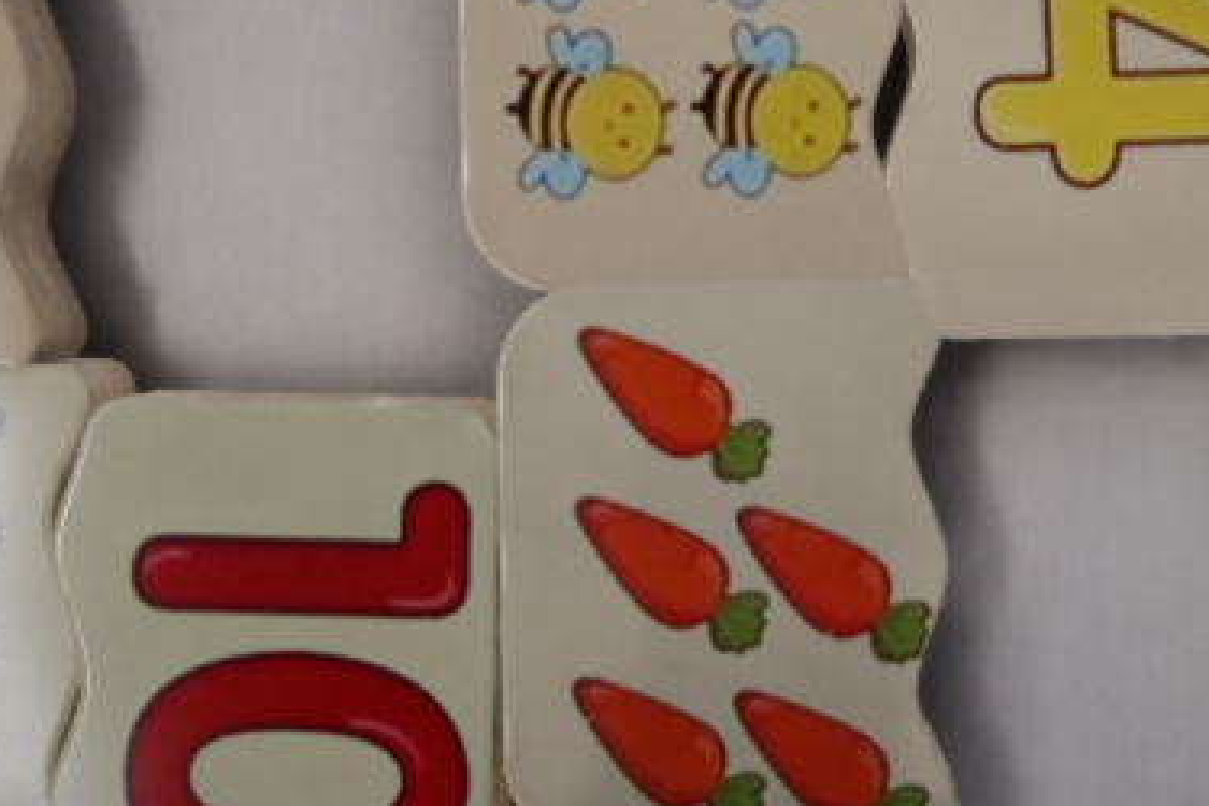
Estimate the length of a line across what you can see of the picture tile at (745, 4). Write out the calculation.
True size: about 2.8 cm
Edges: (458, 10), (902, 2)
Size in the image = sqrt((902 - 458)^2 + (10 - 2)^2) = 444 px
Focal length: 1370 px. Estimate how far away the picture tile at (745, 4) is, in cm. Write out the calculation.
Distance = focal length * true size / size in the image = 1370 * 2.8 / 444 = 8.6 cm
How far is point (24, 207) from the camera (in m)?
0.089
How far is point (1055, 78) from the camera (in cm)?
8.4
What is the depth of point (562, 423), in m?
0.085
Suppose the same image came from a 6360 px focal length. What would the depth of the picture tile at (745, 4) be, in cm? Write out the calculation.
Distance = focal length * true size / size in the image = 6360 * 2.8 / 444 = 40.1 cm
